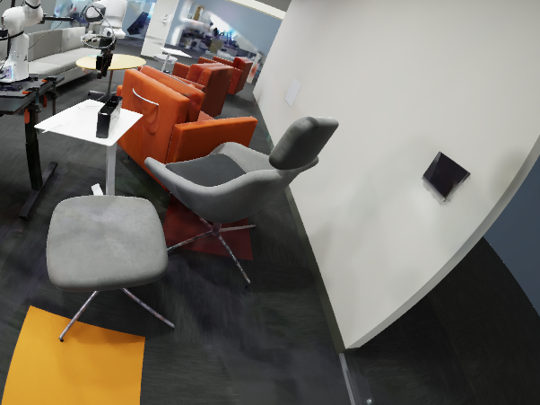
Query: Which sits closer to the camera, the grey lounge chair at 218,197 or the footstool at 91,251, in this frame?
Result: The footstool
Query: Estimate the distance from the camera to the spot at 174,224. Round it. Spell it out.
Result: Five feet
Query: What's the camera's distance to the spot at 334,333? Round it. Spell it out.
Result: Five feet
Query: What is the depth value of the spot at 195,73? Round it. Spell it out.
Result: Seven feet
